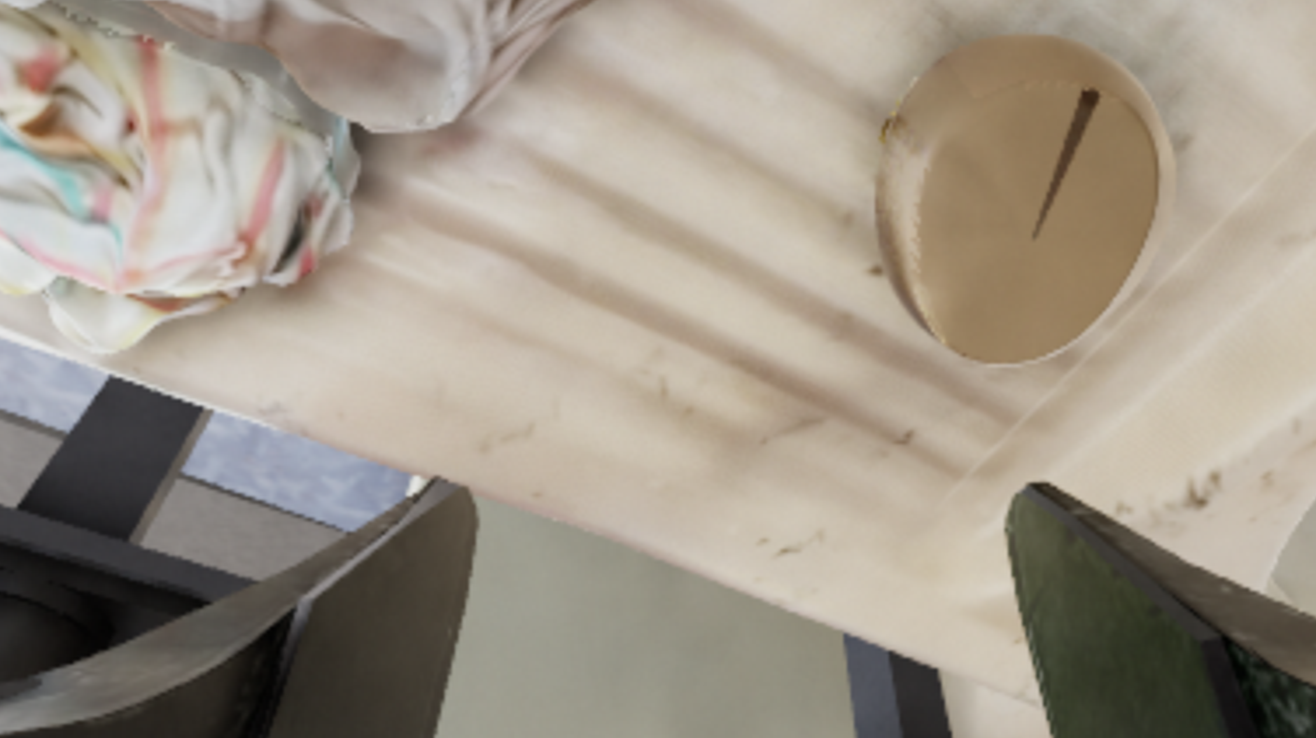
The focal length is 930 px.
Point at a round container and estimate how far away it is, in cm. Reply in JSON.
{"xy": [995, 229], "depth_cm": 25.4}
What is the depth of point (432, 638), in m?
0.133
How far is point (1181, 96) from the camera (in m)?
0.289
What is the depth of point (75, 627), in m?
0.357
